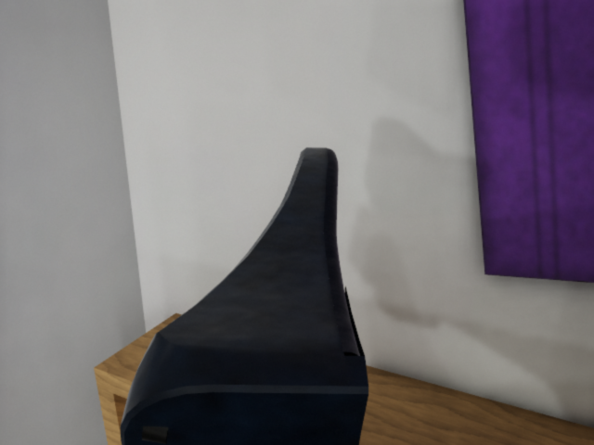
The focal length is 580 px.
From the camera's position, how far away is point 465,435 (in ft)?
0.53

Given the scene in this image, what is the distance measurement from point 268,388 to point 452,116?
0.392 ft

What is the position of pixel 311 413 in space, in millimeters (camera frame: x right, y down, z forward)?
(1, 18, 56)

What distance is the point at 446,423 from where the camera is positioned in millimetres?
167

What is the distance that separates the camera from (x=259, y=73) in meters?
0.18

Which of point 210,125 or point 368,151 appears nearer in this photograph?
point 368,151

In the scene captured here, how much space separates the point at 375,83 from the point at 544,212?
57mm

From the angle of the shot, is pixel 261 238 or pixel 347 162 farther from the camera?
pixel 347 162

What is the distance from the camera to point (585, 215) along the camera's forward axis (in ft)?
0.46

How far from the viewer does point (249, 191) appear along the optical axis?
0.20 metres

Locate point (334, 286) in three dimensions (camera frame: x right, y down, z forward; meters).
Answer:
(0.005, 0.008, 0.075)

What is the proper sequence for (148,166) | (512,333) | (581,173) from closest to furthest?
(581,173)
(512,333)
(148,166)

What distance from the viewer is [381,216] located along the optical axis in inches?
6.94

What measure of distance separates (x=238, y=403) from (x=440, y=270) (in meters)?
0.13

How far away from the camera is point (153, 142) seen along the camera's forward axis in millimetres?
213

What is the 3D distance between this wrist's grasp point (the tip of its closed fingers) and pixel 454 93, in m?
0.04

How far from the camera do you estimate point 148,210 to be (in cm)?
22.6

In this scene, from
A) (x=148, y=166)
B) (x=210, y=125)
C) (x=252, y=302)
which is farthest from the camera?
(x=148, y=166)

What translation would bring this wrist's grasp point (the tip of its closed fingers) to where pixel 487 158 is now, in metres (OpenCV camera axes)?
(0.009, -0.007, 0.022)

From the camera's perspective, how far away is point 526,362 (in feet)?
0.55

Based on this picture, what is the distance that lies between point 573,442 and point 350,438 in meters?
0.13

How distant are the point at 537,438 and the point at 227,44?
0.15m

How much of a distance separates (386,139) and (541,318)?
66 mm

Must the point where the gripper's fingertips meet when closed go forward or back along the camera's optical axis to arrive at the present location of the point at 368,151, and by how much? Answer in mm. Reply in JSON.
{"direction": "forward", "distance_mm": 44}

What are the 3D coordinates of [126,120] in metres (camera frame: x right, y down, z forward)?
(-0.063, -0.038, 0.216)

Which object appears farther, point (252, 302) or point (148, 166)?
point (148, 166)

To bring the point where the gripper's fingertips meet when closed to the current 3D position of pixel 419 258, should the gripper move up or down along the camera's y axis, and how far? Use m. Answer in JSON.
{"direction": "down", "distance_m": 0.020}
